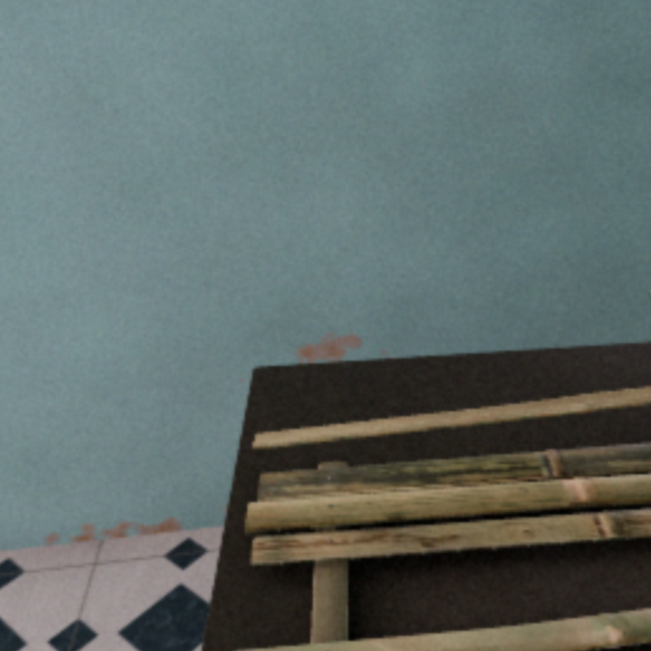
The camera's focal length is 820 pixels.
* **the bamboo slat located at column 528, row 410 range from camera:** 0.73 metres
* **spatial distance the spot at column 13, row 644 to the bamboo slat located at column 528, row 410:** 0.99 metres
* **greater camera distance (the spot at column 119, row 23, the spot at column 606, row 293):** the spot at column 606, row 293
